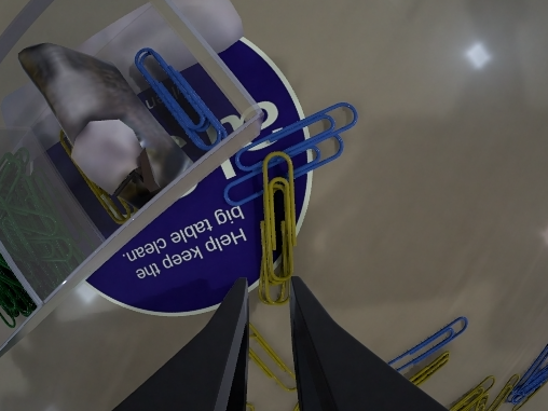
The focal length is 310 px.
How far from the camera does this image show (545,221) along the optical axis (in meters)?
0.127

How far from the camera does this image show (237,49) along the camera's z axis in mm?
111

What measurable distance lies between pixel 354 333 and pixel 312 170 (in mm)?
77

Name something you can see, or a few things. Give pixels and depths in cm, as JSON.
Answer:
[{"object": "blue paper clip", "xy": [292, 126], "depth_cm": 11.5}, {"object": "yellow paper clip", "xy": [265, 283], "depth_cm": 12.3}, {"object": "clear divided box", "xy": [95, 72], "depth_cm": 8.4}]

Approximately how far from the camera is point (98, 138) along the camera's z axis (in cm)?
6.4

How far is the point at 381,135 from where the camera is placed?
118 mm

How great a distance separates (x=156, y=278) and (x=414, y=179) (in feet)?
0.383

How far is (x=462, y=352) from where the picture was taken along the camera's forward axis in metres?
0.138

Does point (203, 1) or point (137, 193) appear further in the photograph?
point (203, 1)

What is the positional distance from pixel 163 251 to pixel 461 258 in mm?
134

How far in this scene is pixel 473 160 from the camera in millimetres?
121

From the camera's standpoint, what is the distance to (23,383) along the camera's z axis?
0.139m

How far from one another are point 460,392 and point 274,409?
4.45 inches

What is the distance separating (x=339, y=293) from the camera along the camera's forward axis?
0.424ft

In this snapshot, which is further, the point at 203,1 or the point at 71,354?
the point at 71,354

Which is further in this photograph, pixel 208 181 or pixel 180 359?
pixel 208 181

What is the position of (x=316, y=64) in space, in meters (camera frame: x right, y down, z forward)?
(0.017, -0.055, 0.113)

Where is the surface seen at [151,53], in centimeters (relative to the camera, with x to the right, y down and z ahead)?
(-4.7, -5.8, 10.5)
